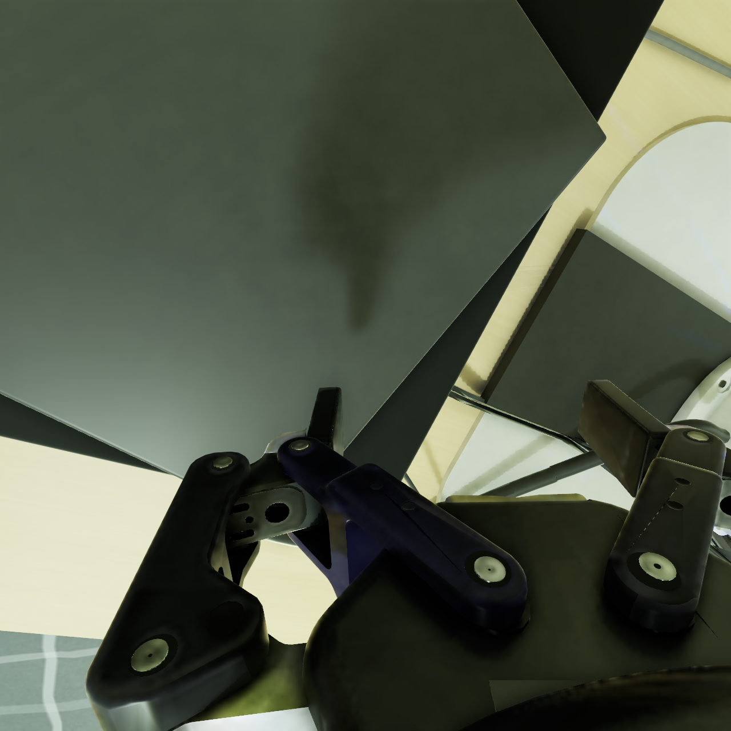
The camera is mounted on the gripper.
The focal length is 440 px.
Q: Which direction, left or right, aligns the end effector with the surface at x=372, y=236? Reply in plain English.
A: In this image, the surface at x=372, y=236 sits on the gripper's left.
Q: How much approach distance remains between the fingertips and the surface at x=372, y=236? Reply in plain English.
A: The forward distance from the fingertips along the gripper's pointing direction to the surface at x=372, y=236 is 2.6cm.
Q: Operator check: the surface at x=606, y=332 left or right of TCP? Reply in plain English.
A: Compared with the jaws, the surface at x=606, y=332 is off to the right.
Q: Check whether the surface at x=259, y=403 sits less than 6cm away from the jaw tips. Return a boolean.
A: False
Q: Is moving up or moving down in the wrist cam view what aims the gripper at the surface at x=372, y=236? Reply in plain English.
A: In the wrist camera image, pointing straight at the surface at x=372, y=236 requires the gripper to move up.
